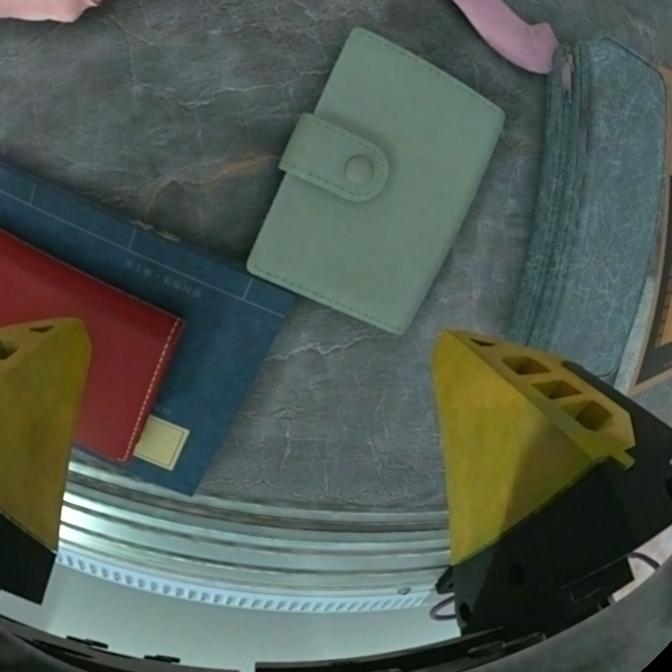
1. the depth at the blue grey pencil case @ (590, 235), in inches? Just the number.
5
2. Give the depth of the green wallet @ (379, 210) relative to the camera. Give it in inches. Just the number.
5
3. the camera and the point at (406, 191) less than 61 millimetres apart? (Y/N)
N.
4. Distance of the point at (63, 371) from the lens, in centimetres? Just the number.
8
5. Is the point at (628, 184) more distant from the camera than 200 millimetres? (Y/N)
N.
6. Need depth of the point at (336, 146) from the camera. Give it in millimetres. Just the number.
121
